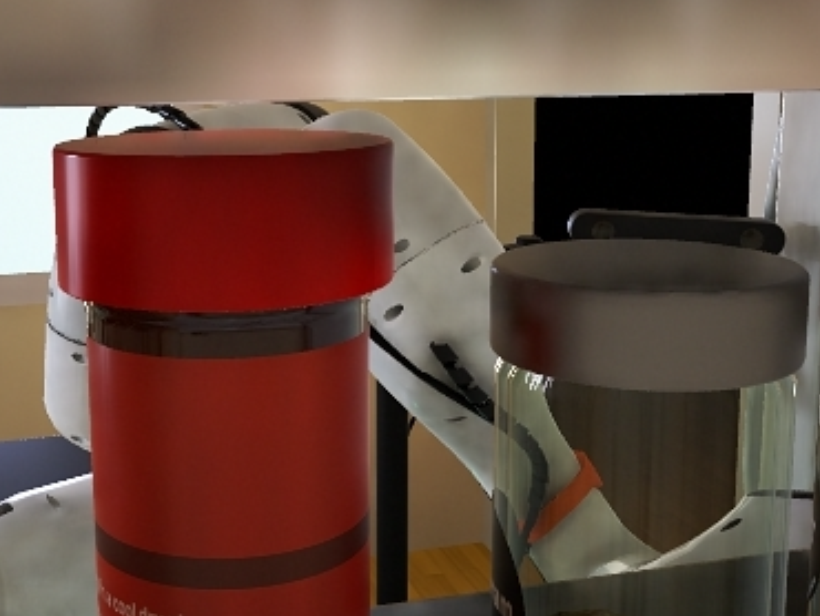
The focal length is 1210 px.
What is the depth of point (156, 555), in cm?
15.5
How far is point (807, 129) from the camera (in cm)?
100.5
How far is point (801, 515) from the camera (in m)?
0.661
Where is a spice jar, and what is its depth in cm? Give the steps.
Location: (688, 348)
Endpoints: (494, 440), (795, 440)
Size in the image = 795 - 494 = 301 px
Physical size ~ 4.0 cm
Distance = focal length * physical size / size in the image = 1210 * 4.0 / 301 = 16.1 cm
